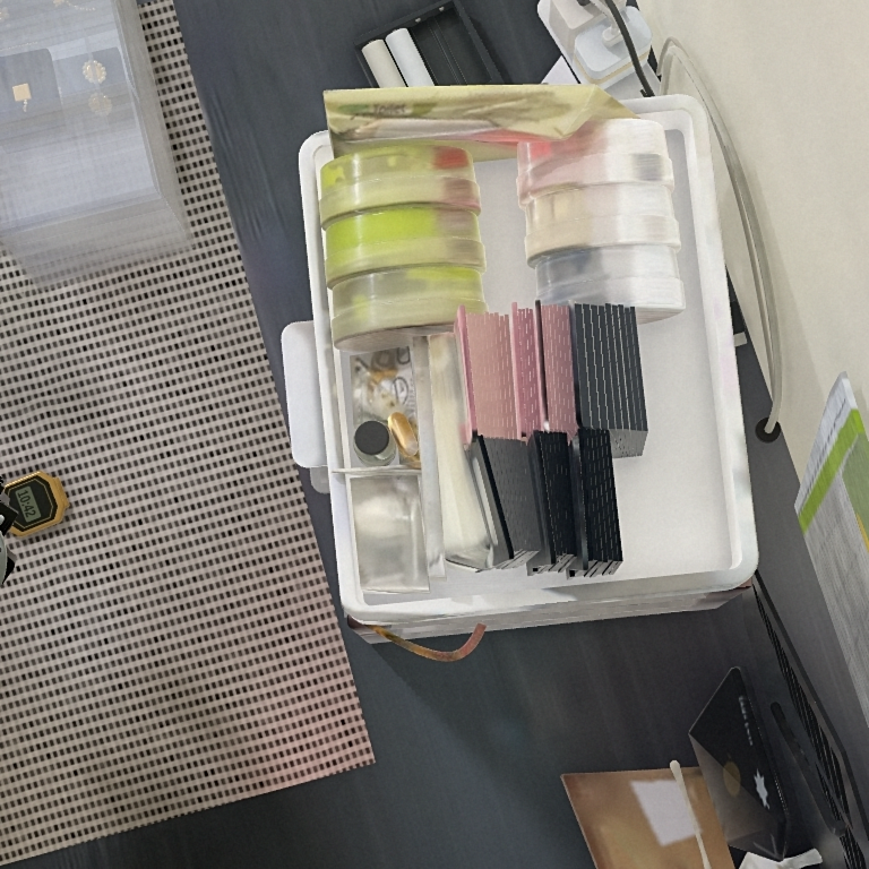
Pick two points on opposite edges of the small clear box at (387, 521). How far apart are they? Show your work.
Real size ~ 5.7 cm
Opposite edges: (383, 475), (395, 594)
Size in pixels = sqrt((395 - 383)**2 + (594 - 475)**2) = 120 px
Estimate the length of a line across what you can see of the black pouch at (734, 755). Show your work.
Real size ~ 9.0 cm
Opposite edges: (715, 691), (766, 858)
Size in pixels = sqrt((766 - 715)**2 + (858 - 691)**2) = 175 px
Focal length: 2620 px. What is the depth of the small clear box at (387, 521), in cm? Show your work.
Depth = focal length * real size / size in pixels = 2620 * 5.7 / 120 = 124.5 cm
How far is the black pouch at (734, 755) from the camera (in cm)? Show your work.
Depth = focal length * real size / size in pixels = 2620 * 9.0 / 175 = 134.7 cm
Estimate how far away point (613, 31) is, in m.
1.431
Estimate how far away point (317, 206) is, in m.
1.271
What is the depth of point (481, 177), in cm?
130.7
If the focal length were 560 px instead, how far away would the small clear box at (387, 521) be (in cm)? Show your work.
Depth = focal length * real size / size in pixels = 560 * 5.7 / 120 = 26.6 cm
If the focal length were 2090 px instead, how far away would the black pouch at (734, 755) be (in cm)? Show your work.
Depth = focal length * real size / size in pixels = 2090 * 9.0 / 175 = 107.5 cm
